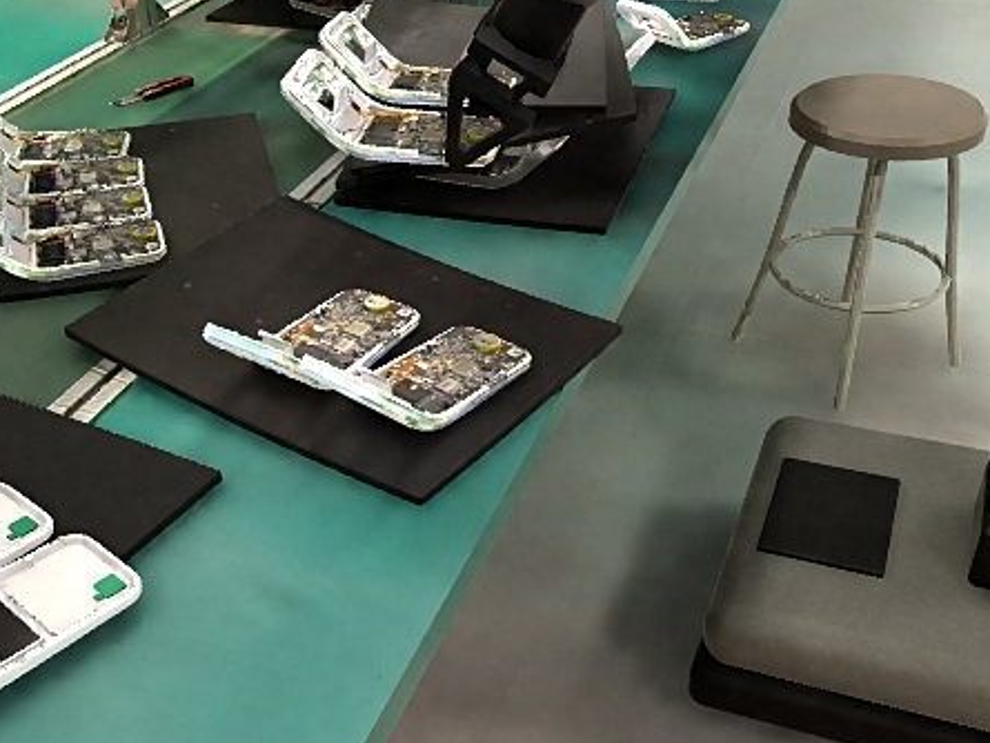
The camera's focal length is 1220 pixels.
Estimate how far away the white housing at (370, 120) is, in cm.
92.7
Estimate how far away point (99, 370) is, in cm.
90.6
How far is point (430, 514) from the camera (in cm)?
75.7
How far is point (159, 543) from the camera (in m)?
0.748
